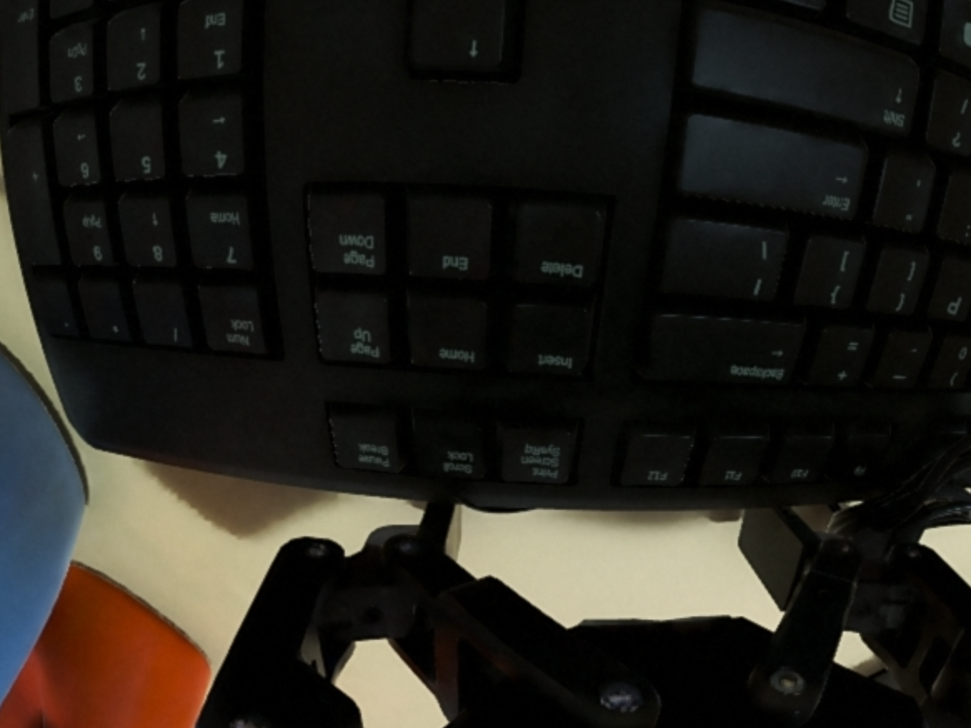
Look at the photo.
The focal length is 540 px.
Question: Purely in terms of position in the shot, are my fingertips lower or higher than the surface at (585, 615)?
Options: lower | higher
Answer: higher

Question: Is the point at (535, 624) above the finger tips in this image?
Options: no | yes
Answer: no

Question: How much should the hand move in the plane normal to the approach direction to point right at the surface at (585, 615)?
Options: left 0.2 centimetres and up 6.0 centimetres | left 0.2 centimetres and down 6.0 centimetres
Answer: left 0.2 centimetres and down 6.0 centimetres

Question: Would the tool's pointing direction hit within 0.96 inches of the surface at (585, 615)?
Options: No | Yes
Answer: No

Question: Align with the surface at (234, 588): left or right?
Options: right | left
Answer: left

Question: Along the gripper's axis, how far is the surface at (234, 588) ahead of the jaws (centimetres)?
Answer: 1.5 centimetres

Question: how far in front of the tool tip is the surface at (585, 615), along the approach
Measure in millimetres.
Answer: 13 millimetres

